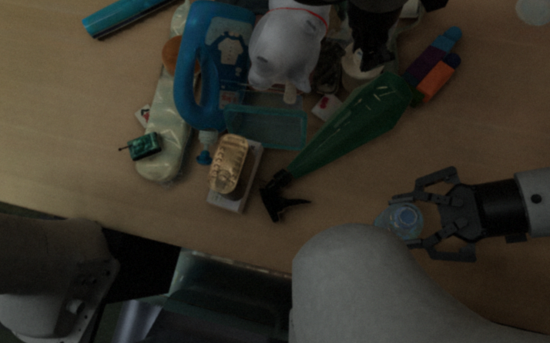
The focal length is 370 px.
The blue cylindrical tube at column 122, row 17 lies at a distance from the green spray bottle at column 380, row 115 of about 0.566 m.
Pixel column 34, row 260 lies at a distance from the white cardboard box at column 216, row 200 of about 0.274 m.
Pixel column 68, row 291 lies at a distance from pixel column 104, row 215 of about 0.153 m.
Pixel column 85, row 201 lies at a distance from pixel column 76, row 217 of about 0.033 m.
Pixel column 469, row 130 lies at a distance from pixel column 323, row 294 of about 0.547 m.
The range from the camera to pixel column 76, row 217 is 0.711 m.
